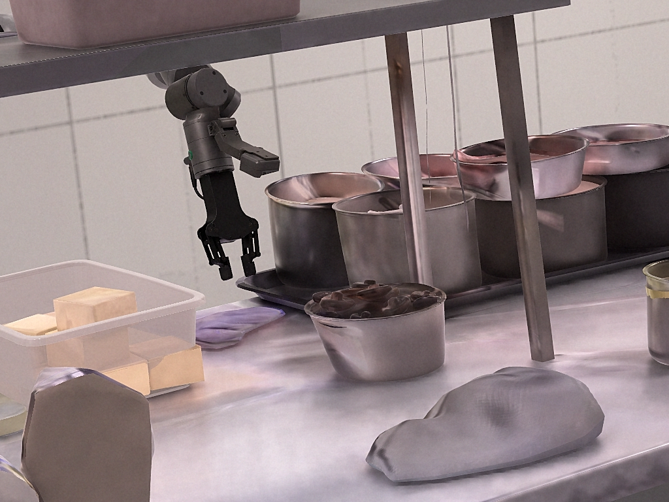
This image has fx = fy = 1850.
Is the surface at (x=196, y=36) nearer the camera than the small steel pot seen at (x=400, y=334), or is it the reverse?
the surface at (x=196, y=36)
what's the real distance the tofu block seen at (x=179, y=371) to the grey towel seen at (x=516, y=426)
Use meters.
0.51 m
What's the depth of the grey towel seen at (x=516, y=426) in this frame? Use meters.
1.95 m
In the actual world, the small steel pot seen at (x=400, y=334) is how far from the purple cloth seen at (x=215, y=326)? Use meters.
0.41 m
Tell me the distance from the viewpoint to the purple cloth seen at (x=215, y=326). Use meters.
2.55 m
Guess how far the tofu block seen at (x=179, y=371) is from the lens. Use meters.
2.28 m
